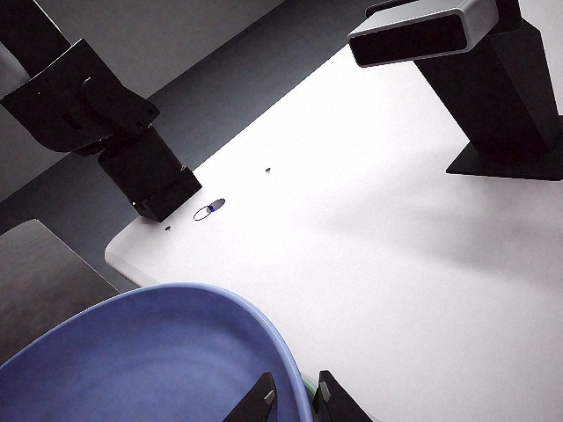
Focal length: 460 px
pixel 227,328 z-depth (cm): 16.2
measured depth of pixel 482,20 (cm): 17.5
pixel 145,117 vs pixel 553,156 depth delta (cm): 15.0
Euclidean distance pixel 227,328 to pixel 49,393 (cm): 9.6
